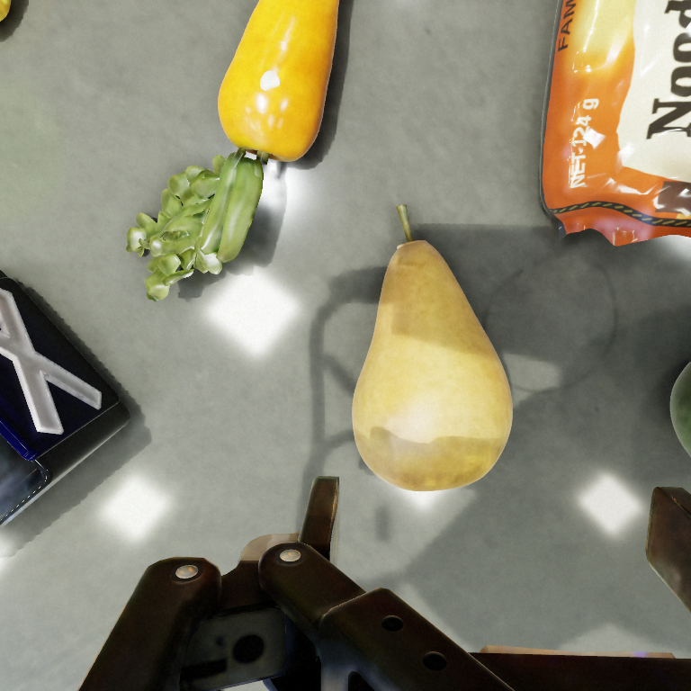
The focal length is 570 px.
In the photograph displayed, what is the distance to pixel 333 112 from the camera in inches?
9.70

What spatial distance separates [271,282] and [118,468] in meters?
0.12

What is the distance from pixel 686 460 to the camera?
27.1cm

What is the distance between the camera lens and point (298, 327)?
0.27 m

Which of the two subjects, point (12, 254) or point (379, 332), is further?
point (12, 254)

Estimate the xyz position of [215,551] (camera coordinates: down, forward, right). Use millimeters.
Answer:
(106, 291, -67)

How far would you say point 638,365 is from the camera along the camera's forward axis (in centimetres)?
26.3

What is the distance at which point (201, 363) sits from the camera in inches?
10.68

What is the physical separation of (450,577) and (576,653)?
21.4cm

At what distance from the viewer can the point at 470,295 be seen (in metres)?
0.26

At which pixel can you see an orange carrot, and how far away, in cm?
(270,56), 20.8 cm

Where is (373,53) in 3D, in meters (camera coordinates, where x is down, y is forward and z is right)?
(-0.124, 0.241, 0.012)

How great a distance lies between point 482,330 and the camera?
0.23 m

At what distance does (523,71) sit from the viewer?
9.45 inches

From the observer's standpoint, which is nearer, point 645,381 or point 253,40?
point 253,40

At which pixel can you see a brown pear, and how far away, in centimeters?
(435,350), 21.2 centimeters

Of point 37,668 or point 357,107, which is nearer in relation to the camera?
point 357,107

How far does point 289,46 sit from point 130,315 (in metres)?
0.14

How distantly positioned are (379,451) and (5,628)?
0.797 feet
